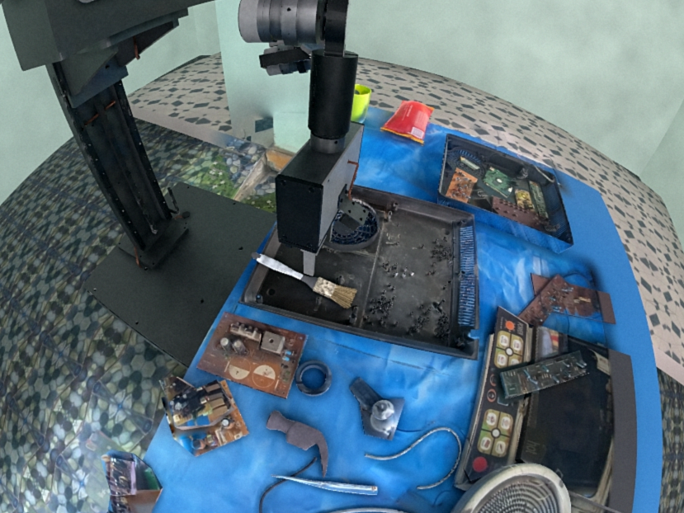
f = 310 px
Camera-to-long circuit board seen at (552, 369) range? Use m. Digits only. 0.402
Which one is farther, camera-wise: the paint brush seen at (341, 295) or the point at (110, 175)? point at (110, 175)
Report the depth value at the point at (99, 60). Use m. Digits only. 0.270
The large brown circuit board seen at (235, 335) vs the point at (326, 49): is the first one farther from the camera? yes
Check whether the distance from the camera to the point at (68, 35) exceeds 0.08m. yes
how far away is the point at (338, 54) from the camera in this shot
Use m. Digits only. 0.220
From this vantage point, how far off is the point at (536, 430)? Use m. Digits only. 0.345
